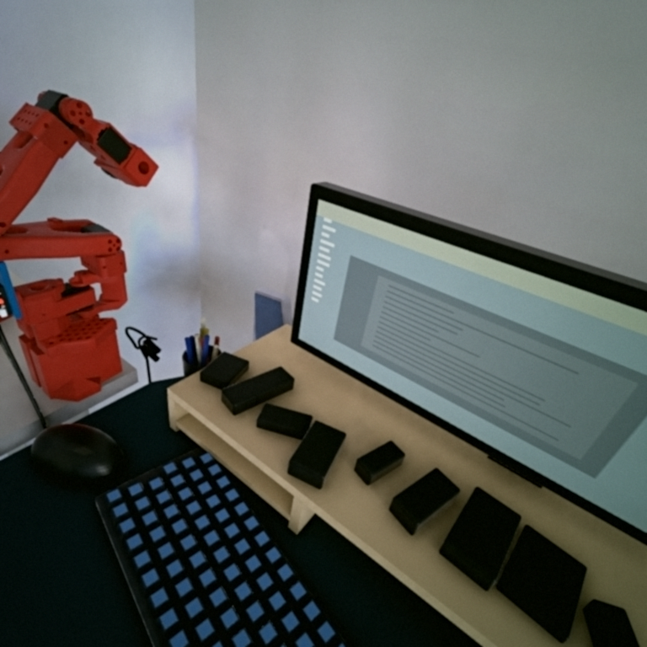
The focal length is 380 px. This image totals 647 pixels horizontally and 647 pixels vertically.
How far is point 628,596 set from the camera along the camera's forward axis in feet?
1.090

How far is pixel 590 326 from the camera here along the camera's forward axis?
0.307 meters

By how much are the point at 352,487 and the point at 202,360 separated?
25.7 cm

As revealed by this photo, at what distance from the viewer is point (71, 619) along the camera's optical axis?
31.6 centimetres

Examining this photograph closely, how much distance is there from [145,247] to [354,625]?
1074 millimetres

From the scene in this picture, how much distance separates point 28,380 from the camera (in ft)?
1.671

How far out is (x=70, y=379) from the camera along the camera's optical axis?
0.488m

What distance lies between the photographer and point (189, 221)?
1.208m

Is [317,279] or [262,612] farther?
[317,279]

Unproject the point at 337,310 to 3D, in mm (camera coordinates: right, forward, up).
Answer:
(17, 456, 16)

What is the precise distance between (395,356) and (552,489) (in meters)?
0.199

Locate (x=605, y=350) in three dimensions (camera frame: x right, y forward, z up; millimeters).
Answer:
(227, 308, -22)

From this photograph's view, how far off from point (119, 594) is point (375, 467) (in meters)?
0.253

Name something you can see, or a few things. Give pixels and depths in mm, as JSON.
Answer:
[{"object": "keyboard", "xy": [224, 581], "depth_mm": 340}, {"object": "mouse", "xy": [69, 448], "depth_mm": 409}]

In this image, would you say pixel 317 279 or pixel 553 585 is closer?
pixel 553 585

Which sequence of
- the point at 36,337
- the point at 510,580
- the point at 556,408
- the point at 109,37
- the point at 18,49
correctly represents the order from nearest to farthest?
the point at 510,580
the point at 556,408
the point at 36,337
the point at 18,49
the point at 109,37

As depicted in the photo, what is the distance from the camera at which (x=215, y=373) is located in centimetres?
46.7

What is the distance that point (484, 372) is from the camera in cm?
37.4
